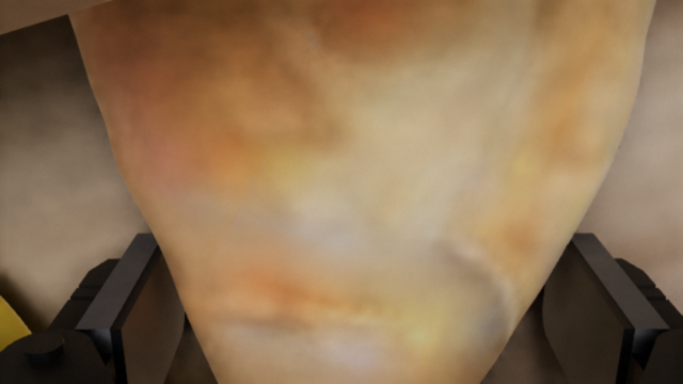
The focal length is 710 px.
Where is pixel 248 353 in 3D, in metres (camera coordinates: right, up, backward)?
(-0.016, -0.028, -0.121)

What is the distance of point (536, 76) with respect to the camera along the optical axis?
0.11 m

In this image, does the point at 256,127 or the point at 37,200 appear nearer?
the point at 256,127

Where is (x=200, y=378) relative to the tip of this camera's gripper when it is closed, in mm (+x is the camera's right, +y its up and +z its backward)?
(-35, -24, -15)

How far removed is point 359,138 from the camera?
105mm

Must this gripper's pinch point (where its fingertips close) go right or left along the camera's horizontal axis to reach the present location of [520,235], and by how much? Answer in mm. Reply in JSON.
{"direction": "right", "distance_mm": 26}

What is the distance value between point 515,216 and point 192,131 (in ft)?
0.18

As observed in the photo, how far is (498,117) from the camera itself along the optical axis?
0.367 ft

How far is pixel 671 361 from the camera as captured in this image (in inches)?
3.61

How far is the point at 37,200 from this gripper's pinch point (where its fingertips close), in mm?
69

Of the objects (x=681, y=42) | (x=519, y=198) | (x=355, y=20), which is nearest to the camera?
(x=355, y=20)

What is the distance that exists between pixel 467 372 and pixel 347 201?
0.135 feet

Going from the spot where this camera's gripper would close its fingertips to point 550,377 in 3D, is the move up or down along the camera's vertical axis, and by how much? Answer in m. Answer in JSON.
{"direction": "down", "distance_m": 0.024}

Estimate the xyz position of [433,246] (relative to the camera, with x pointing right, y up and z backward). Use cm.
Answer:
(1.5, -0.9, -11.7)

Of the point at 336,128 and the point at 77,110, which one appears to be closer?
the point at 336,128

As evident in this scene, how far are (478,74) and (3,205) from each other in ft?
0.34

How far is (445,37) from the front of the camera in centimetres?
10.2

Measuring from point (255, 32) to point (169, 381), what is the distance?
8.7 centimetres

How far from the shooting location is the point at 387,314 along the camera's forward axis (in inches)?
4.59

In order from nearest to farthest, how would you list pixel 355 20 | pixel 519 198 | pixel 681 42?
pixel 355 20
pixel 519 198
pixel 681 42

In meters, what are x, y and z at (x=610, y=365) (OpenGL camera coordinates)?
(0.040, -0.026, -0.106)

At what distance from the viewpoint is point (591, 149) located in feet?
0.39

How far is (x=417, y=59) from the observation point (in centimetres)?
10.2

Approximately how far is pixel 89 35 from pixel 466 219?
0.220ft

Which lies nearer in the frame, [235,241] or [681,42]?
[235,241]

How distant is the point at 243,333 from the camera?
0.12m

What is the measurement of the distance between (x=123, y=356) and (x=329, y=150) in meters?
0.04
